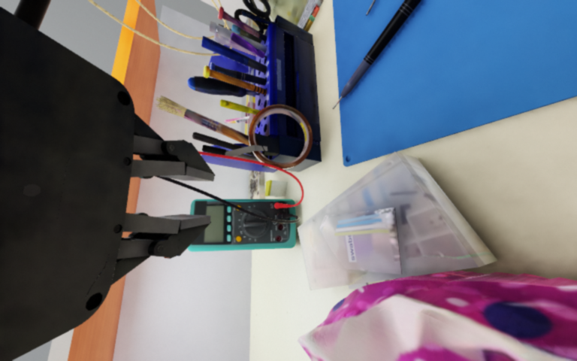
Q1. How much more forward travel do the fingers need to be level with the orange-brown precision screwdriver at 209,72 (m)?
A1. 0.059m forward.

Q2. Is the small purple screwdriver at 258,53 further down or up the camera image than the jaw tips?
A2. In the camera image, the small purple screwdriver at 258,53 appears further up.

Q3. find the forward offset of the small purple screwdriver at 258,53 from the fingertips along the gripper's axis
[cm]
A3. 11.0cm forward.

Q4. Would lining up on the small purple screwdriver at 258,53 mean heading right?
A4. Yes.

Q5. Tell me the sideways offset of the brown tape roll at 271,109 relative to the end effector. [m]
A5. For the brown tape roll at 271,109: 0.044m right.

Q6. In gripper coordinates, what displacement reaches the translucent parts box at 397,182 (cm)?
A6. The fingertips will meet the translucent parts box at 397,182 after a gripper-frame move of 16.6cm right, 1.3cm up and 1.3cm forward.

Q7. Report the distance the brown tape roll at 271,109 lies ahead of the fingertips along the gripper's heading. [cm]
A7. Approx. 9.0cm.

